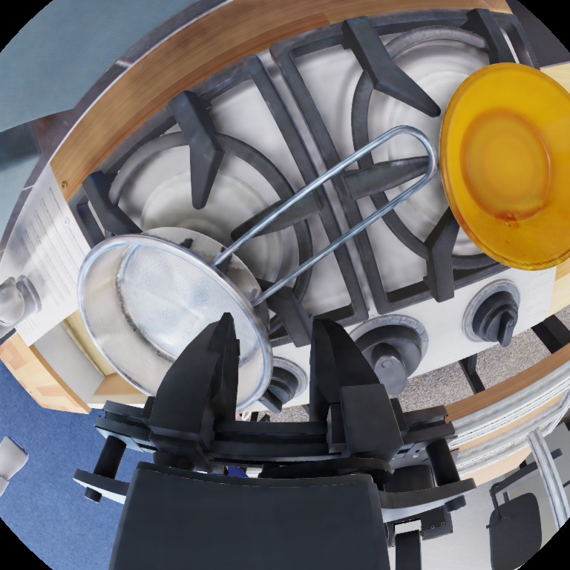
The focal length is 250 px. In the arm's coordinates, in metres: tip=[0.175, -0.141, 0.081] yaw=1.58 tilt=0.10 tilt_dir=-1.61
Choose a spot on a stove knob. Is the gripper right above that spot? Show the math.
Stove knob: pixel (501, 322)
Spot straight below the gripper: (281, 302)
Error right in the image ≈ 0.129 m
Error up in the image ≈ -0.011 m
Image right, in the arm's axes = (cos(yaw), sin(yaw)) = (cos(1.58), sin(1.58)) = (-0.009, 1.000)
Image up, in the arm's axes = (-sin(yaw), cos(yaw)) = (-1.000, -0.009)
Move = error right × image right + error up × image up = 0.129 × (-0.009, 1.000) + (-0.011) × (-1.000, -0.009) = (0.010, 0.129) m
Target = tip + move = (0.175, -0.141) + (0.010, 0.129) = (0.185, -0.012) m
Distance to move = √(0.010² + 0.129²) = 0.129 m
Lined up (within 0.02 m)? 0.129 ≥ 0.02, so no
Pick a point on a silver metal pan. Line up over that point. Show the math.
Silver metal pan: pixel (154, 286)
Spot straight below the gripper: (281, 302)
Error right in the image ≈ -0.065 m
Error up in the image ≈ 0.006 m
Image right, in the arm's axes = (cos(yaw), sin(yaw)) = (cos(1.58), sin(1.58)) = (-0.009, 1.000)
Image up, in the arm's axes = (-sin(yaw), cos(yaw)) = (-1.000, -0.009)
Move = error right × image right + error up × image up = -0.065 × (-0.009, 1.000) + 0.006 × (-1.000, -0.009) = (-0.005, -0.065) m
Target = tip + move = (0.175, -0.141) + (-0.005, -0.065) = (0.170, -0.206) m
Distance to move = √((-0.005)² + (-0.065)²) = 0.065 m
Already lined up (within 0.02 m)? 0.065 ≥ 0.02, so no
